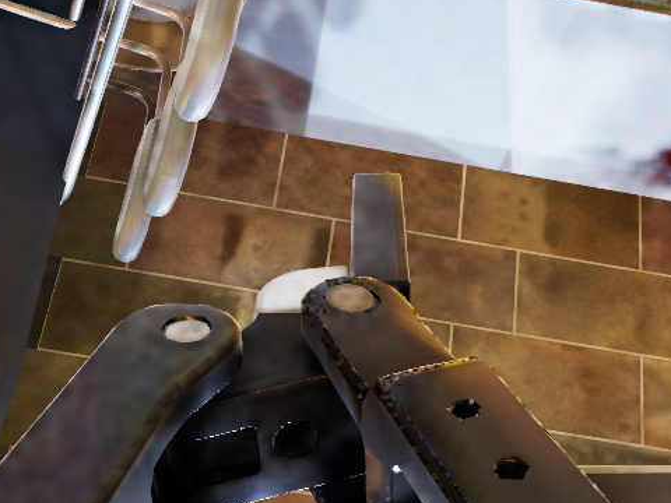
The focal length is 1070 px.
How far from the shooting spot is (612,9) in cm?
46.2

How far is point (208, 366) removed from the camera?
0.111m

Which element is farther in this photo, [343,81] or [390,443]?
[343,81]

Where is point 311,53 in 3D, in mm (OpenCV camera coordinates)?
(-12, -95, 514)

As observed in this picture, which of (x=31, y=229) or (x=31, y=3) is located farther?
(x=31, y=3)

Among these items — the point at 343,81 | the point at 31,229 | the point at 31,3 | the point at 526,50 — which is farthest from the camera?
the point at 343,81

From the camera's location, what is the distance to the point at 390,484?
99mm

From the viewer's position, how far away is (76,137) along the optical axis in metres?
0.380

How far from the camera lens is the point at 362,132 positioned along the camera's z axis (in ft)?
1.855

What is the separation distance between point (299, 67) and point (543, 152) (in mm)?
137

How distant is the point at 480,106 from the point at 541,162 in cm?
5.7

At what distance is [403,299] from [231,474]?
28 millimetres

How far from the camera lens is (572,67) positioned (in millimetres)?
499

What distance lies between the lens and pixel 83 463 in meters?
0.096

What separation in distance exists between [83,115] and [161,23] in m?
0.138

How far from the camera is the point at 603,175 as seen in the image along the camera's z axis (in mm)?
572

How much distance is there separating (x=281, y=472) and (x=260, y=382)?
0.012 meters

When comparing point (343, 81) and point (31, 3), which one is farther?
point (343, 81)

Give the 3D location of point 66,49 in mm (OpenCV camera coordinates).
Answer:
(-108, -81, 431)

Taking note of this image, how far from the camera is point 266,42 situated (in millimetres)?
511

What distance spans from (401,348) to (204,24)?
21.3 centimetres

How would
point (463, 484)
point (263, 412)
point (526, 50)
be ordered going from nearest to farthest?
1. point (463, 484)
2. point (263, 412)
3. point (526, 50)

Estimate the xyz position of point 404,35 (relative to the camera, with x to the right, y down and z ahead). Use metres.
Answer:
(0.032, -0.099, 0.494)
